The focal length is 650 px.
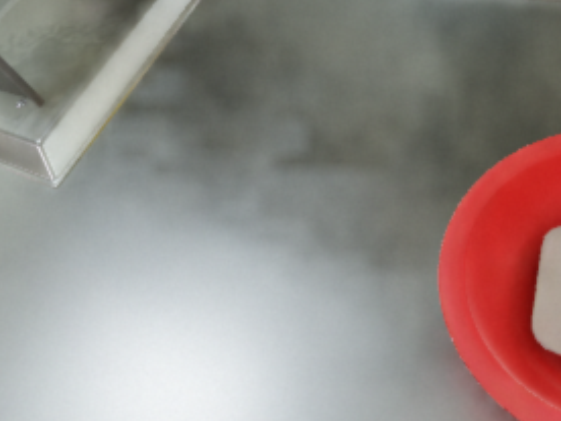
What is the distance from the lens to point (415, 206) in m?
0.434

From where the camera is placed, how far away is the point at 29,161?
58.1 cm

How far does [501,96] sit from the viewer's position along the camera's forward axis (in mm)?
454

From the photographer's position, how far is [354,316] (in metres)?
0.410

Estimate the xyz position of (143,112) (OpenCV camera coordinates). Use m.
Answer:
(-0.120, -0.088, 0.579)

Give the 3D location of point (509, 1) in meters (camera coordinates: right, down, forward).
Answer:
(0.185, -0.169, 0.497)

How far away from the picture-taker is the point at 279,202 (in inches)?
18.73

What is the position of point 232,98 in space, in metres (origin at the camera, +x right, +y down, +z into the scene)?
(-0.039, -0.097, 0.549)

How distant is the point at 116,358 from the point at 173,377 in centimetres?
4.8

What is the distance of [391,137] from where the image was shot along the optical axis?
47.0 cm

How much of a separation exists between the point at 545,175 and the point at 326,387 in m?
0.180

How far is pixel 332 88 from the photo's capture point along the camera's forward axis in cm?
51.5

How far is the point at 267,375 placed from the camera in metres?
0.411

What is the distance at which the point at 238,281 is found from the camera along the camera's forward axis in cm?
45.3
